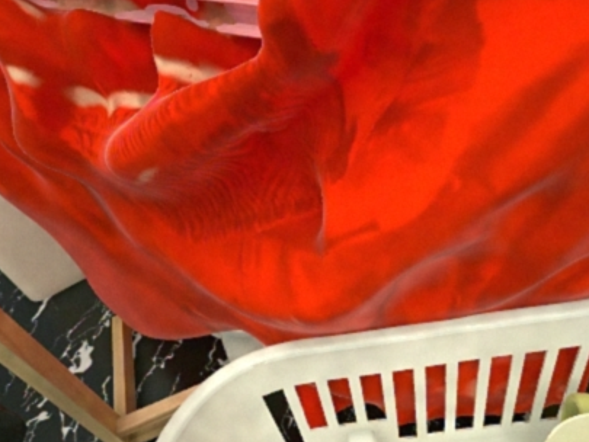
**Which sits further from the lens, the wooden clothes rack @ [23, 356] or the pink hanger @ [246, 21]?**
the wooden clothes rack

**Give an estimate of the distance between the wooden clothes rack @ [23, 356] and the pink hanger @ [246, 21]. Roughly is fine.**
~26cm

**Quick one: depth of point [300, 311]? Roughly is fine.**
~22cm

